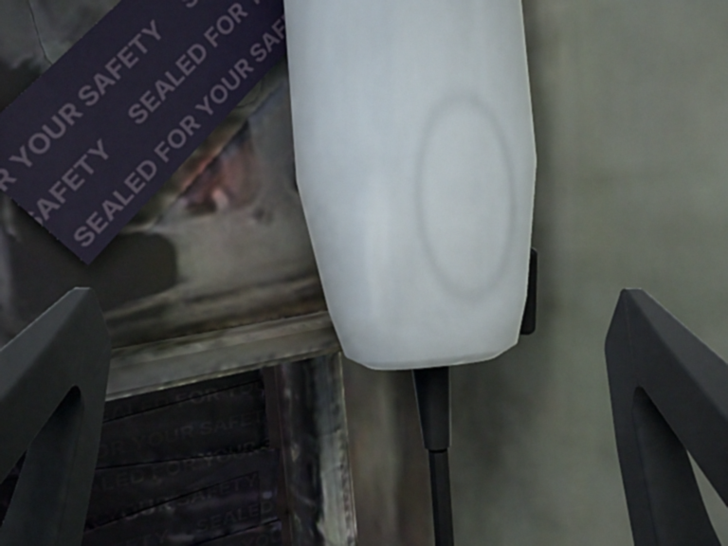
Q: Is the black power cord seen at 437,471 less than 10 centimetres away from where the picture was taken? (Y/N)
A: N
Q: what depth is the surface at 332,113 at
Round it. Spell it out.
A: eighteen centimetres
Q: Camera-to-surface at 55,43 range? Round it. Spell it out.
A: eighteen centimetres
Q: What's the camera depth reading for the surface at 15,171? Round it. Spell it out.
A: eighteen centimetres
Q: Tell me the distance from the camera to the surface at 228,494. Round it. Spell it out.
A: twenty-six centimetres
